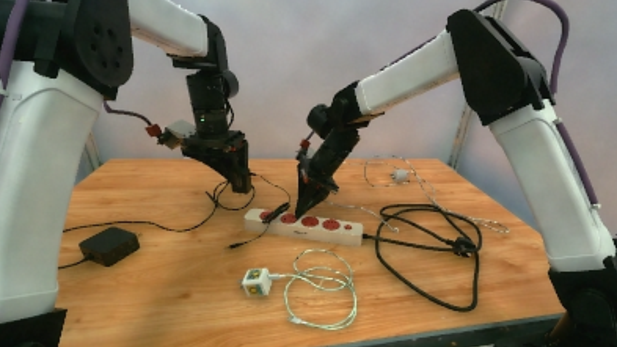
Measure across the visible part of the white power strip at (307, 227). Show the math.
Physical size ≈ 25.5 cm
Opposite edges: (245, 218), (367, 236)
Apparent size = √((367 − 245)² + (236 − 218)²) = 123 px
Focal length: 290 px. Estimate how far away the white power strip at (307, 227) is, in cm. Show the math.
Distance = focal length × physical size / apparent size = 290 × 25.5 / 123 = 60.1 cm
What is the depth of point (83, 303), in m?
0.42
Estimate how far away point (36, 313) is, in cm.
22.4
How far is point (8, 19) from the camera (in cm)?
21.1
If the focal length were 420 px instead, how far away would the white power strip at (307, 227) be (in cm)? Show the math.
Distance = focal length × physical size / apparent size = 420 × 25.5 / 123 = 87.1 cm
